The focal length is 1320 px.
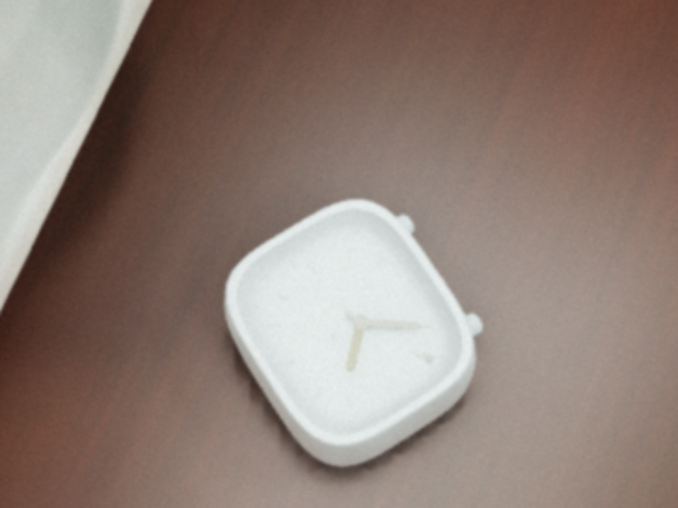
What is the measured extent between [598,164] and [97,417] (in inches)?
9.38

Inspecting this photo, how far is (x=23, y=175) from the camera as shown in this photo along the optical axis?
49.2 cm

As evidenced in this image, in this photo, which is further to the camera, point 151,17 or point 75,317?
point 151,17

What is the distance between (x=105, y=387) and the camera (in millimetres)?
551

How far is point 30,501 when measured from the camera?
537mm

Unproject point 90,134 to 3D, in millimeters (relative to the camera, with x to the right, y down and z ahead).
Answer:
(-107, -51, 586)

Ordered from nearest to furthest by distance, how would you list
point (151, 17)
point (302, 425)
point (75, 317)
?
point (302, 425), point (75, 317), point (151, 17)

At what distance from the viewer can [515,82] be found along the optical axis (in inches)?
23.17

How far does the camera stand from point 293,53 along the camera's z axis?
1.954 ft

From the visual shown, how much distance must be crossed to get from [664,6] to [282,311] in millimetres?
230

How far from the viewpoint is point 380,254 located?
0.532 meters

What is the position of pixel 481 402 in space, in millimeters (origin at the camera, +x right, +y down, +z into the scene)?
(59, 62, 544)

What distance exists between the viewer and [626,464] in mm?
534

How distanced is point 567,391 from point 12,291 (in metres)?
0.235

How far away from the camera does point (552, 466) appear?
1.754ft

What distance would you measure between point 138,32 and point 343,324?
17.3 centimetres
